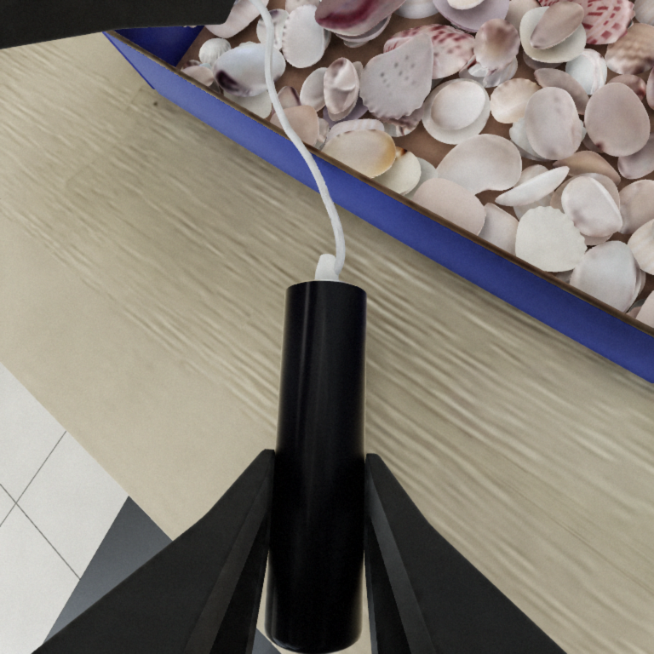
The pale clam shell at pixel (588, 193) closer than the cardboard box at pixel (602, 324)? No.
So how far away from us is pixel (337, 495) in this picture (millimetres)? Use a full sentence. The camera depth at pixel (337, 495) is 96 mm.
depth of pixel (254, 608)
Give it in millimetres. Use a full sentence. The distance from the camera to pixel (254, 608) comes out to 86 mm.
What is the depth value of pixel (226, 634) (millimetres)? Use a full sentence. The picture puts pixel (226, 634) at a depth of 81 mm.
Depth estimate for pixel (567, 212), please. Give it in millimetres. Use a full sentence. Seen from the camera, pixel (567, 212) lies at a depth of 147 mm.
